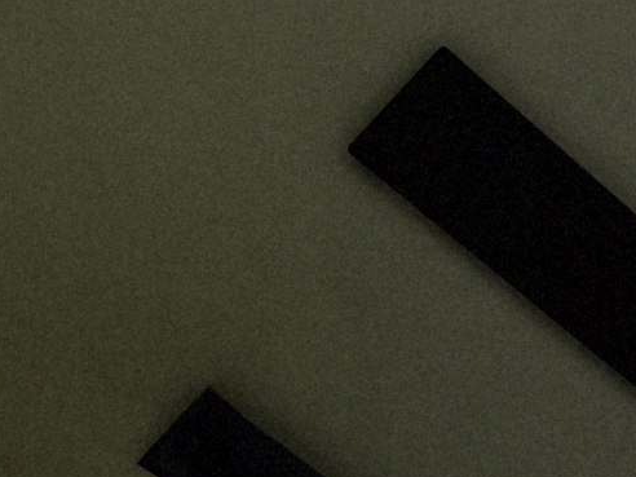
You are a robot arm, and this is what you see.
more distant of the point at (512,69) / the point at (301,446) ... the point at (301,446)
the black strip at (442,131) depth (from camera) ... 4 inches
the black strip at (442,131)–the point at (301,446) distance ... 2 inches
